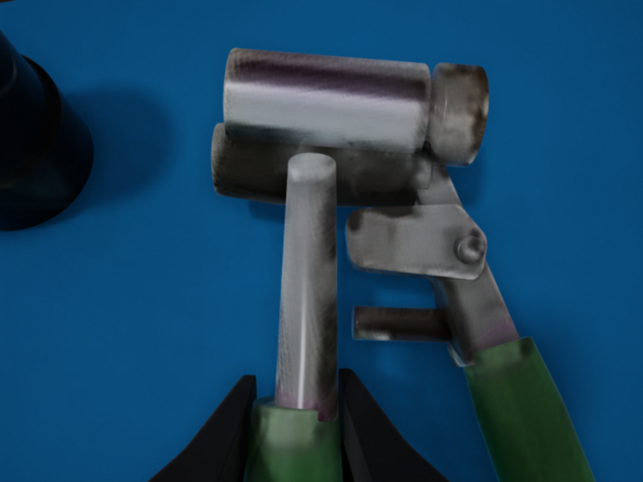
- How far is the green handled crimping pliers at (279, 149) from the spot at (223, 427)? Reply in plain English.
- A string stretched from the green handled crimping pliers at (279, 149) to the spot at (223, 427) would measure 2.4 inches.
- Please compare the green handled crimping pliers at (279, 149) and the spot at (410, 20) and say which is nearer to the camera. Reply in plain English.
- Between the green handled crimping pliers at (279, 149) and the spot at (410, 20), the one that comes first in depth is the green handled crimping pliers at (279, 149).
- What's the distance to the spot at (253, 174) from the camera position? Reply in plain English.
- The range from the camera to the spot at (253, 174) is 4.5 inches.
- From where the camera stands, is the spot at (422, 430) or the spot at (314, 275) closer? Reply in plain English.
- In this photo, of the spot at (422, 430) and the spot at (314, 275), the one closer to the camera is the spot at (314, 275).
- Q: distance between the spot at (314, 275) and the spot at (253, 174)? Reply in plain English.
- distance from the spot at (314, 275) to the spot at (253, 174) is roughly 1.4 inches
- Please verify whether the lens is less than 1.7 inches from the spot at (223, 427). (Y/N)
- N
